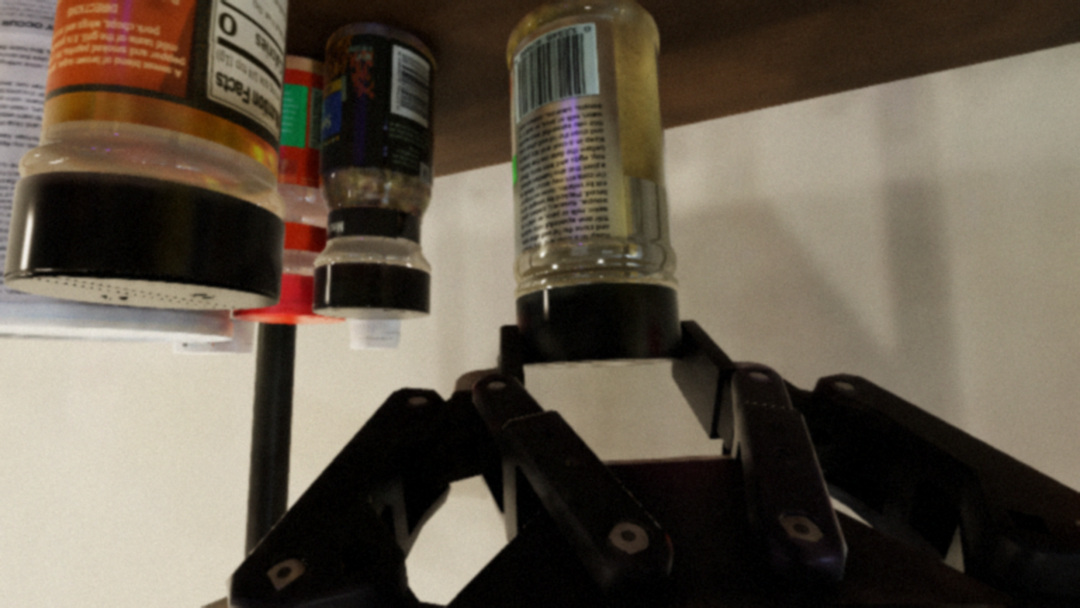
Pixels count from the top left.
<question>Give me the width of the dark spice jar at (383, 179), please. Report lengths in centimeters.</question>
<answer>5.0</answer>
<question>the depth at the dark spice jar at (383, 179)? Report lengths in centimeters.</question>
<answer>21.7</answer>
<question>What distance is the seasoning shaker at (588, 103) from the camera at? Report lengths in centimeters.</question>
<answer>15.2</answer>
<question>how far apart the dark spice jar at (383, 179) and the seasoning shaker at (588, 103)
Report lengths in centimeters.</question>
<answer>10.6</answer>
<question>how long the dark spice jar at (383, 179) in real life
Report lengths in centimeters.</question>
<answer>10.9</answer>
